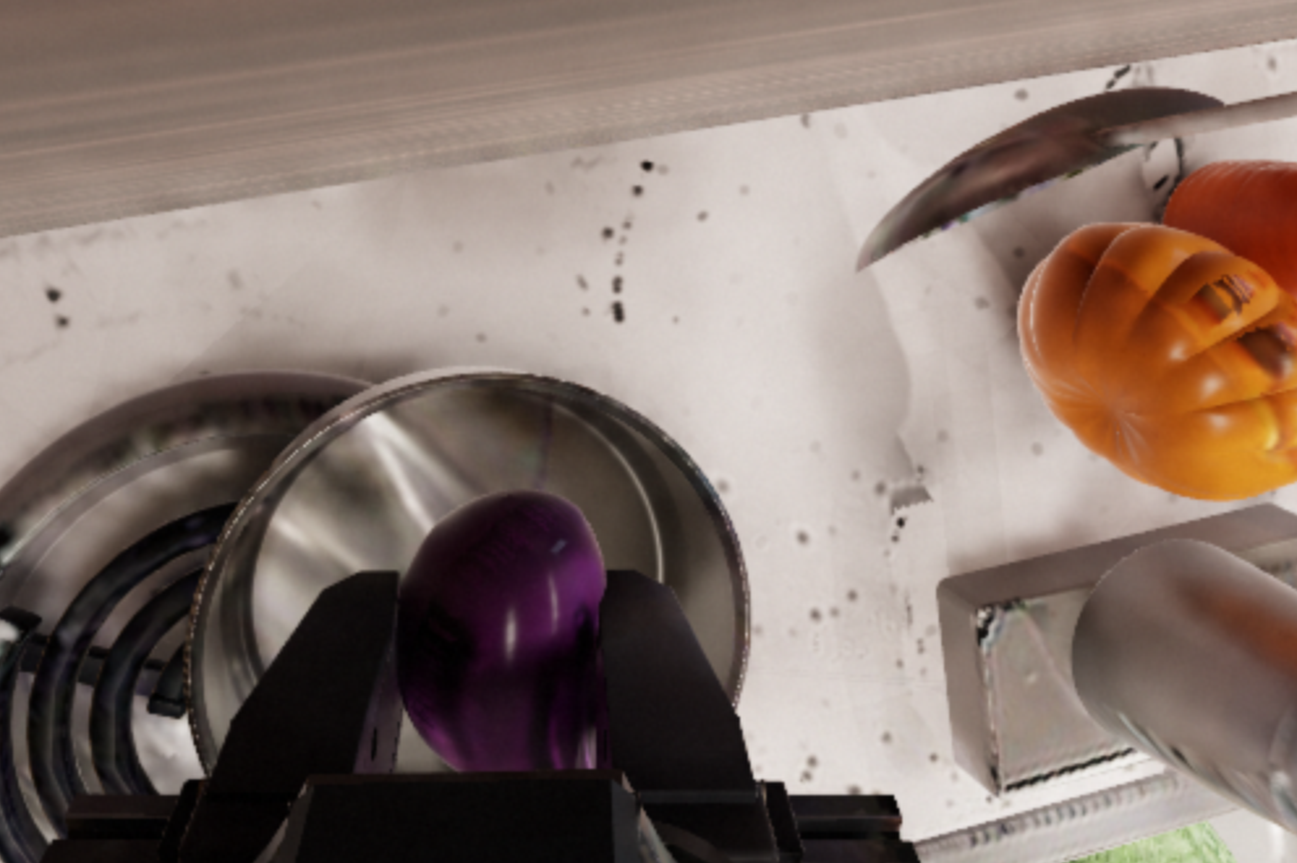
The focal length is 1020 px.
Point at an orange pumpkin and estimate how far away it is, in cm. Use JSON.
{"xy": [1167, 362], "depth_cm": 18.1}
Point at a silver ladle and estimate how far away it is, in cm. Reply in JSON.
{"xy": [1096, 132], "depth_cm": 13.2}
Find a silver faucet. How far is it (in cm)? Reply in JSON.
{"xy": [1246, 628], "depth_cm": 19.1}
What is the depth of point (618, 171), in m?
0.211
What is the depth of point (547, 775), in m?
0.090
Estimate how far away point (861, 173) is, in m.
0.220
